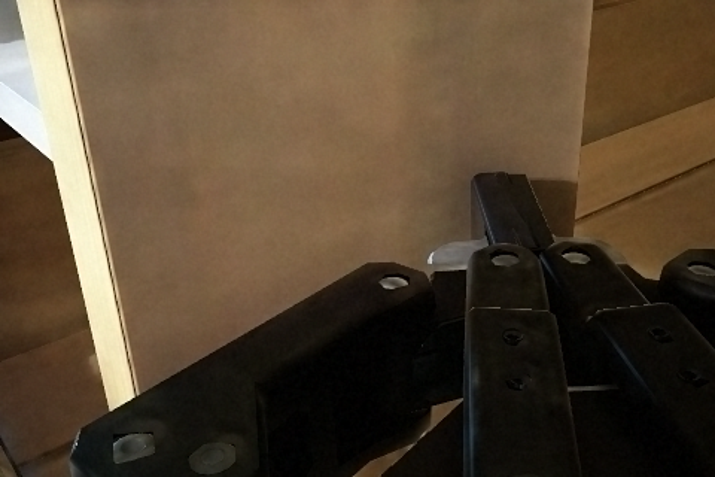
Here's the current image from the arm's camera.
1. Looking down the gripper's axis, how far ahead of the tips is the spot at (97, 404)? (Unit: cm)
13.0cm.
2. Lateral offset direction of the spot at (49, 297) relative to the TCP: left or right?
Left.
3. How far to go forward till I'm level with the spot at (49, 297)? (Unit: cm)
18.4cm.
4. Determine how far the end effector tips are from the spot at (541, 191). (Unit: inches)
0.8in.
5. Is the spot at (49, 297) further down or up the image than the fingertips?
Down.
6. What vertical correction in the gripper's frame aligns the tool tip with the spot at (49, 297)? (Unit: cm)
Down by 12.6cm.
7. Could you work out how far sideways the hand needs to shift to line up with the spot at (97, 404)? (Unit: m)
Left by 0.145m.
